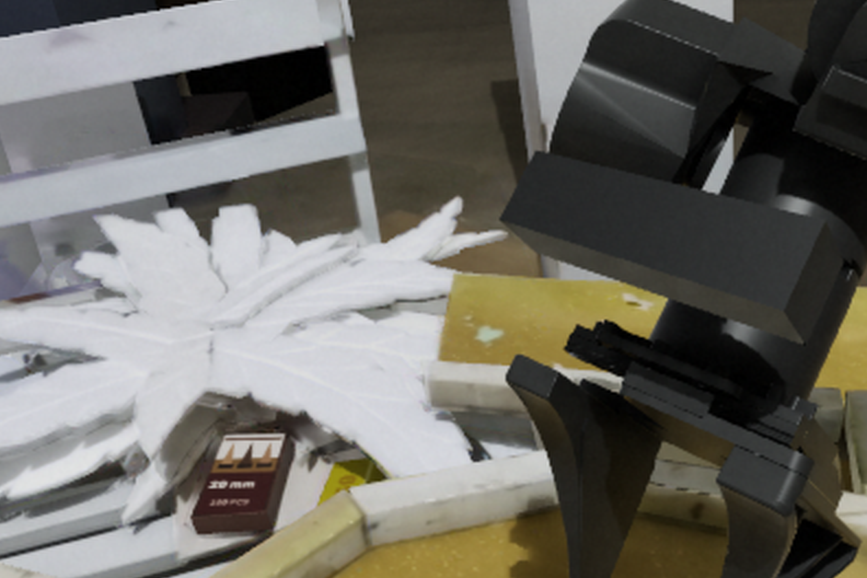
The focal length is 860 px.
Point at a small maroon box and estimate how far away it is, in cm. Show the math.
Pixel: (252, 471)
Edges: (208, 474), (282, 494)
Span in the image = √((282 − 208)² + (494 − 474)²) = 77 px
Real span ≈ 6.2 cm
Distance = focal length × real span ÷ span in the image = 860 × 6.2 ÷ 77 = 69.2 cm
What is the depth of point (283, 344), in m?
0.751
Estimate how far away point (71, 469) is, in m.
0.687
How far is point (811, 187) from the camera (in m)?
0.289
